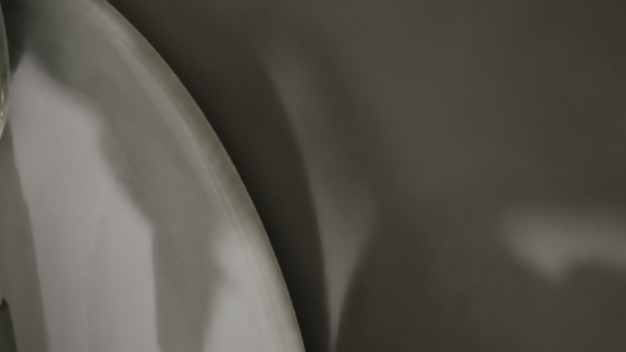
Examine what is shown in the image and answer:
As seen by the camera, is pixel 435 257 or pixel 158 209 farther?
pixel 158 209

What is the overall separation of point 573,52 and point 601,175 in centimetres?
1.3

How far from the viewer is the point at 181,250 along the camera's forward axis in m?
0.149

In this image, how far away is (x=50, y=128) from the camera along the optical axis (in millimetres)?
165

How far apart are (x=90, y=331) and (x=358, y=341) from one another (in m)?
0.055

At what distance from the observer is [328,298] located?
0.469 ft

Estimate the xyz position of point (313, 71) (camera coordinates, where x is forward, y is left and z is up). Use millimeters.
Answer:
(136, 0, 14)

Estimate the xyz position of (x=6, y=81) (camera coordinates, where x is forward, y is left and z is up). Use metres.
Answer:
(0.149, 0.045, 0.014)

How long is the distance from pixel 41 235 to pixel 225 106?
49 mm

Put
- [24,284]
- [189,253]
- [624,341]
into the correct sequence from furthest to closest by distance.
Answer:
[24,284], [189,253], [624,341]

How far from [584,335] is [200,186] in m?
0.052

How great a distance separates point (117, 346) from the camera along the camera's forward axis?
0.169 metres

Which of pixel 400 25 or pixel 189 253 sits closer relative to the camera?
pixel 400 25

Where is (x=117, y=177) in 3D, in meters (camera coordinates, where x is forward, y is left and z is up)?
(0.156, 0.030, 0.000)

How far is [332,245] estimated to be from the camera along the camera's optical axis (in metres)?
0.140

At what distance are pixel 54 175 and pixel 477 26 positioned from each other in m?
0.081

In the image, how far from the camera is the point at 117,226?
0.527 ft

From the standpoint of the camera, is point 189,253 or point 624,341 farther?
point 189,253

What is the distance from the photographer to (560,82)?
0.374ft

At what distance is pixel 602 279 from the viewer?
11.6 centimetres

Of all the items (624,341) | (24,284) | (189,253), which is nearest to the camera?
(624,341)

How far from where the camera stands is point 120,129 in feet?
0.493

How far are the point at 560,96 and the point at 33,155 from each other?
0.307 ft
